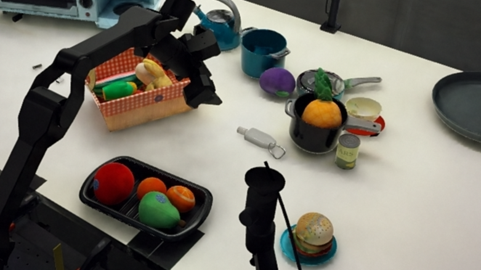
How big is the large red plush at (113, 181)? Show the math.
Physical span ≈ 8.1 cm
Edge pixels: (97, 198), (127, 168)
Span in the image = √((127 - 97)² + (198 - 168)²) = 42 px
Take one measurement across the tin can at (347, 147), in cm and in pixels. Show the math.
Physical span ≈ 7.5 cm
Edge pixels: (344, 169), (350, 134)
Span in the image = √((350 - 344)² + (169 - 134)²) = 36 px
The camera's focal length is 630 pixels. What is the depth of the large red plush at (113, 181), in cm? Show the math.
Depth = focal length · physical span / span in the image = 630 · 8.1 / 42 = 121.5 cm
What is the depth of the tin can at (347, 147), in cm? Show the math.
Depth = focal length · physical span / span in the image = 630 · 7.5 / 36 = 131.2 cm
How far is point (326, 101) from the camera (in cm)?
131.0
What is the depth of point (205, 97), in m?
1.214
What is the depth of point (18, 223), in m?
1.255
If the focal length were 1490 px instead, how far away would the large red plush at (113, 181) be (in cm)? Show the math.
Depth = focal length · physical span / span in the image = 1490 · 8.1 / 42 = 287.4 cm
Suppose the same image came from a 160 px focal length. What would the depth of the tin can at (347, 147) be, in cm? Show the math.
Depth = focal length · physical span / span in the image = 160 · 7.5 / 36 = 33.3 cm
